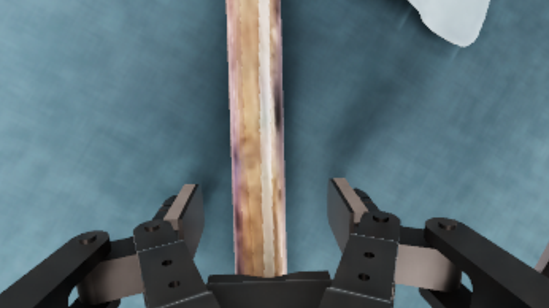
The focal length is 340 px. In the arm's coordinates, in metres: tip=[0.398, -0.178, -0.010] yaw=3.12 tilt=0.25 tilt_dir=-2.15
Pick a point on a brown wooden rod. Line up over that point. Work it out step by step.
Brown wooden rod: pixel (251, 16)
Spot straight below the gripper: (260, 196)
Error right in the image ~ -0.004 m
Error up in the image ~ 0.079 m
Image right, in the arm's axes = (cos(yaw), sin(yaw)) = (cos(3.12), sin(3.12)) = (-1.000, 0.022)
Image up, in the arm's axes = (-sin(yaw), cos(yaw)) = (-0.022, -1.000)
Move = error right * image right + error up * image up = -0.004 * (-1.000, 0.022) + 0.079 * (-0.022, -1.000) = (0.002, -0.079) m
New position = tip + move = (0.398, -0.178) + (0.002, -0.079) = (0.400, -0.257) m
Distance to move = sqrt(0.002**2 + (-0.079)**2) = 0.079 m
Lined up to begin with (within 0.02 m)? 0.079 >= 0.02, so no
